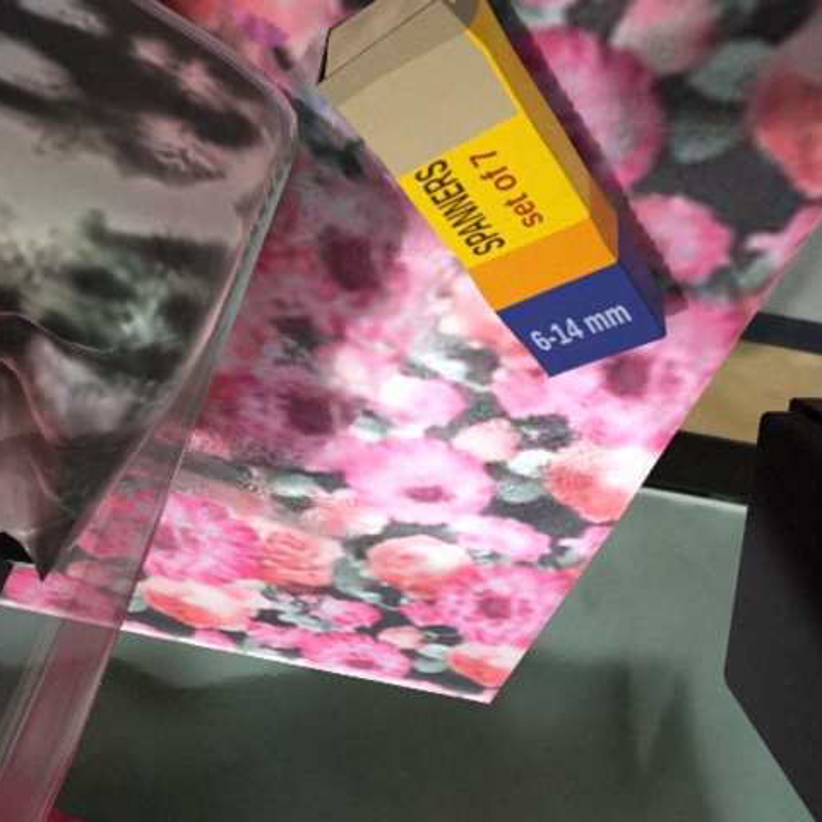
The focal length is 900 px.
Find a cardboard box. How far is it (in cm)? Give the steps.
Pixel: (588, 298)
Edges: (429, 223), (568, 138)
Size in pixels = √((568 - 429)² + (223 - 138)²) = 163 px
Physical size ≈ 3.9 cm
Distance from the camera = focal length × physical size / size in pixels = 900 × 3.9 / 163 = 21.5 cm
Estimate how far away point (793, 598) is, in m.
0.072
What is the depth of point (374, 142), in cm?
21.1
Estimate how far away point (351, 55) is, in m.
0.198
